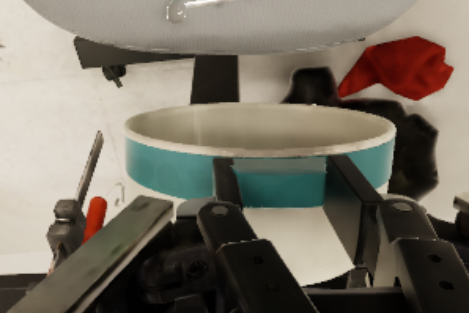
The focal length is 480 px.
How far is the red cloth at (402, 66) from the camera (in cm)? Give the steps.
Real size ≈ 23.2 cm
Edge pixels: (354, 65), (452, 69)
Size in the image = √((452 − 354)² + (69 − 65)²) = 98 px
Depth = focal length × real size ÷ size in the image = 480 × 23.2 ÷ 98 = 113.6 cm
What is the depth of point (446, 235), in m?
0.12
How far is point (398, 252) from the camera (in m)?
0.10
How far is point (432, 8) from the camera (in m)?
1.04
